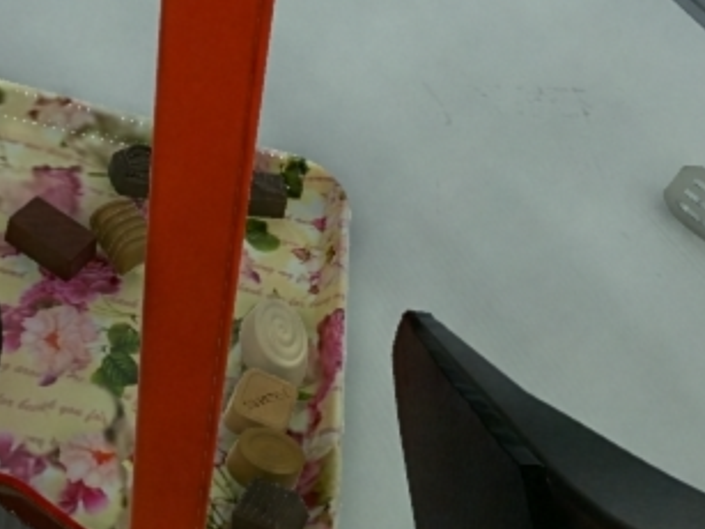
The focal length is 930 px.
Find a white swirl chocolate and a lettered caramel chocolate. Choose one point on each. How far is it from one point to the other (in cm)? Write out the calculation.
White swirl chocolate: at (281, 355), depth ~ 38.1 cm
Lettered caramel chocolate: at (272, 408), depth ~ 36.5 cm
Difference in the image plane ~ 1.8 cm
Depth difference = 38.1 - 36.5 = 1.6 cm
Total distance = sqrt(difference in the image plane**2 + depth difference**2) = sqrt(1.8**2 + 1.6**2) = 2.4 cm
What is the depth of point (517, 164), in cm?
54.1
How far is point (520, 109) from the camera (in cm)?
58.1
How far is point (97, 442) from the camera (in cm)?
34.9
